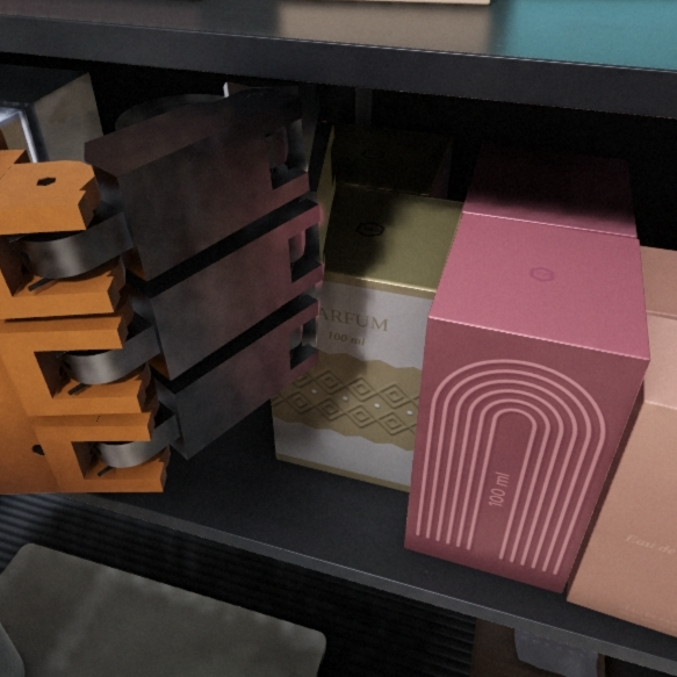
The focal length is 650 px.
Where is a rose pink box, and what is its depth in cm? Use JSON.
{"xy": [525, 407], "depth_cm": 27.1}
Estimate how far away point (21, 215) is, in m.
0.147
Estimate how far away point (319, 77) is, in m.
0.196
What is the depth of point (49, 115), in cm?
35.9
